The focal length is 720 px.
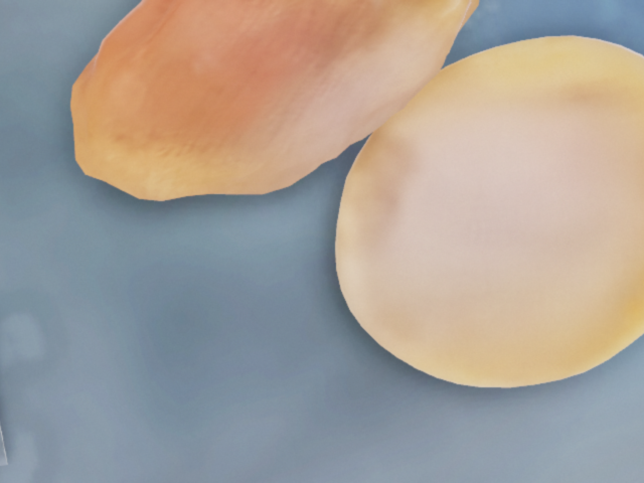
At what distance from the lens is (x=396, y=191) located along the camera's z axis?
17.8 centimetres

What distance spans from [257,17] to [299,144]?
0.03m

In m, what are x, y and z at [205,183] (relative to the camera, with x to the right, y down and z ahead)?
(-0.027, -0.014, 0.168)

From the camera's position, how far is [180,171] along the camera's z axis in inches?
6.51

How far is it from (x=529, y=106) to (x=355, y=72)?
46 mm

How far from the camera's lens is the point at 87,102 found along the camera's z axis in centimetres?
16.4

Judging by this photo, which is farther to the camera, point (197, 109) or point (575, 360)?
point (575, 360)

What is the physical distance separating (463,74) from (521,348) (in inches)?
2.74

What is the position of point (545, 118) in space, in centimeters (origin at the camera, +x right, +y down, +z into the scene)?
(5.5, -3.0, 17.9)

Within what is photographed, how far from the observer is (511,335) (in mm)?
180

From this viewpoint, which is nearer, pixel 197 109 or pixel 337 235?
pixel 197 109

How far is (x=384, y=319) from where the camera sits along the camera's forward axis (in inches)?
7.06

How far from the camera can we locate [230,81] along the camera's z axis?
0.534 ft

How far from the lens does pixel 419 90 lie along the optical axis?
178 millimetres

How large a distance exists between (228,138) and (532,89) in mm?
77

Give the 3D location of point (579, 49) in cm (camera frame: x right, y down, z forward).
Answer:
(6.4, -4.8, 18.1)

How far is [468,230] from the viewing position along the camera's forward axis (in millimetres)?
178

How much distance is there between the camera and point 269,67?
0.17 m

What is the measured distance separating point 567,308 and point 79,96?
0.13 meters

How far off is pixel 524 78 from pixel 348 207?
0.05 m
